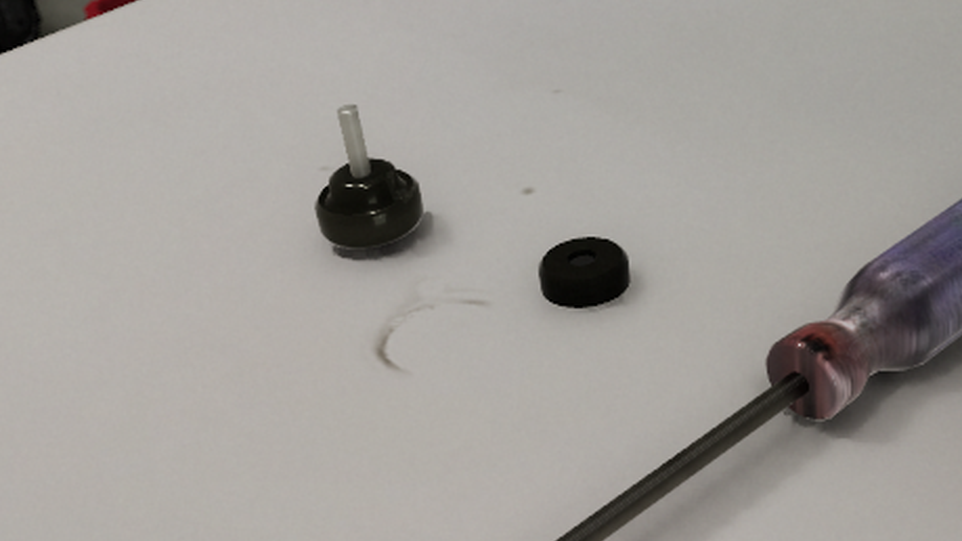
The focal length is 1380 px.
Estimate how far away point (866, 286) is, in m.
0.262
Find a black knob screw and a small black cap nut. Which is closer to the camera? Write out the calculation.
Black knob screw: at (392, 208), depth: about 34.0 cm
Small black cap nut: at (589, 271), depth: about 30.7 cm
Compare the depths: 30.7 < 34.0
Answer: small black cap nut
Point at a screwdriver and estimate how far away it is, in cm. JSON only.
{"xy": [887, 336], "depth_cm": 25.8}
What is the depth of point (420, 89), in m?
0.426
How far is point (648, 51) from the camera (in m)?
0.415
